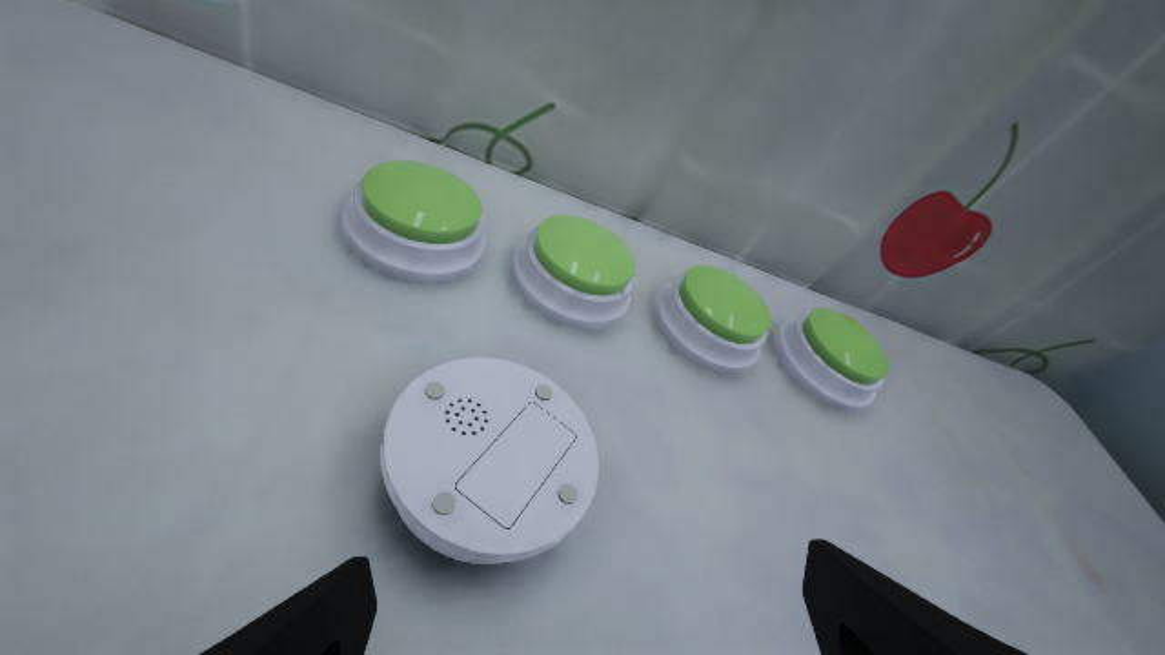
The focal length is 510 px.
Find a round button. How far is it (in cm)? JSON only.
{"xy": [517, 492], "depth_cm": 19.5}
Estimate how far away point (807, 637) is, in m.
0.25
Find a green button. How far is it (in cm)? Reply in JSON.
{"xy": [441, 217], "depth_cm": 29.5}
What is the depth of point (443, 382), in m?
0.21
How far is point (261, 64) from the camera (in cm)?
38.8
